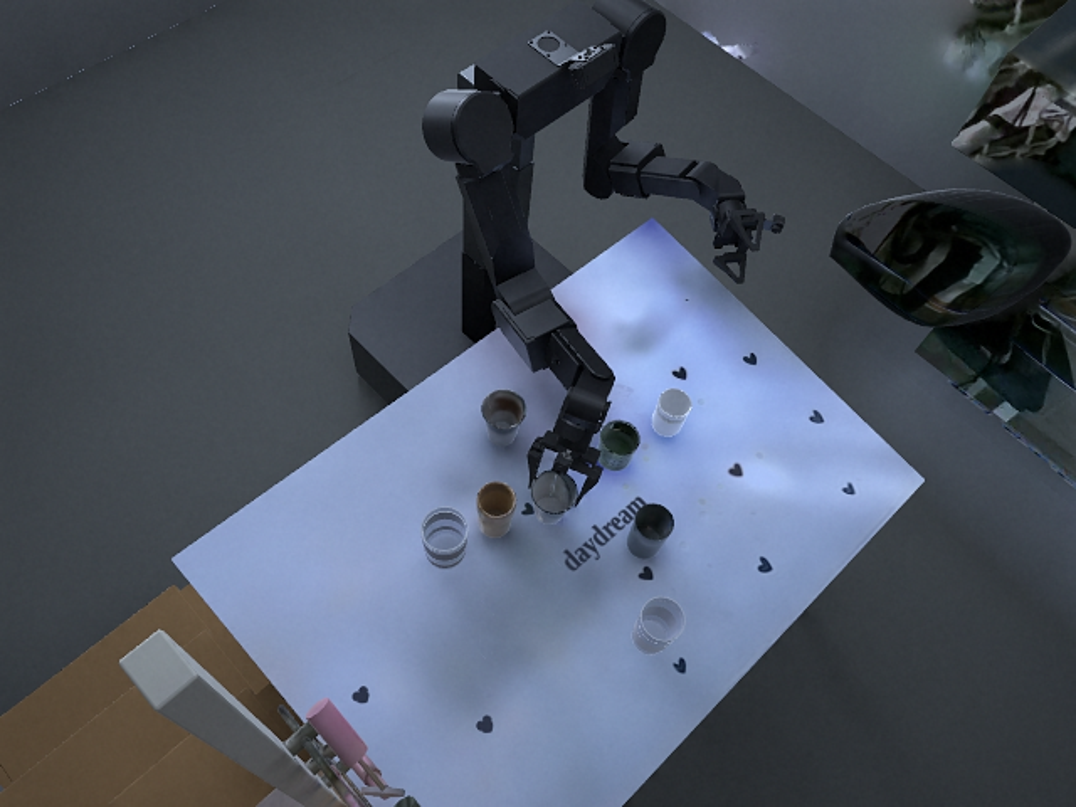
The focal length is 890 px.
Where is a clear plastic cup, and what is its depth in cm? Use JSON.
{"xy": [666, 622], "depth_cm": 153.2}
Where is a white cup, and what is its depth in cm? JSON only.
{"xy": [673, 404], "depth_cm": 173.3}
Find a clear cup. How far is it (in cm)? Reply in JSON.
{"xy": [448, 547], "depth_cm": 159.4}
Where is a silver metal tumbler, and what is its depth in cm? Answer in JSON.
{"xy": [560, 496], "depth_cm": 161.9}
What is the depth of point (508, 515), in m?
1.519
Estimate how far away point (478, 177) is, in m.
1.500
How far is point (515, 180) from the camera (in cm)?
193.9
